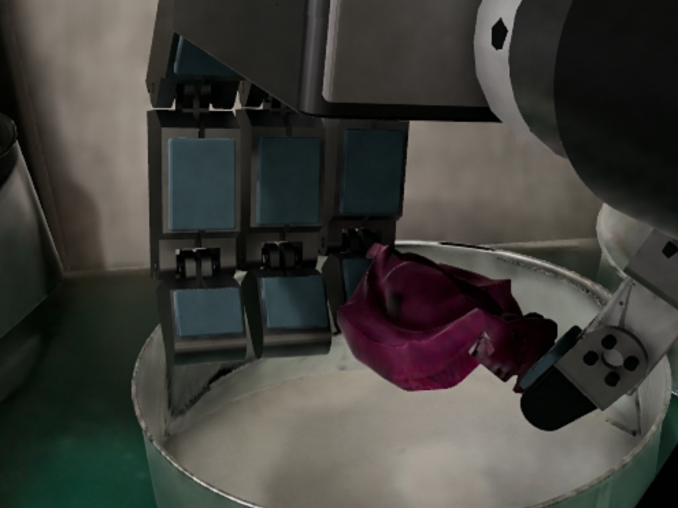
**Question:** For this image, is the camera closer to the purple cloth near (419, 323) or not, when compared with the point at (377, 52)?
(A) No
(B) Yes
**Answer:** A

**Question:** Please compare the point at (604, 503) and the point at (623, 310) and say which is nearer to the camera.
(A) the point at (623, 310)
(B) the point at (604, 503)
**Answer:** A

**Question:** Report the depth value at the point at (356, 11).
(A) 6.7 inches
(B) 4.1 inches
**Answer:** A

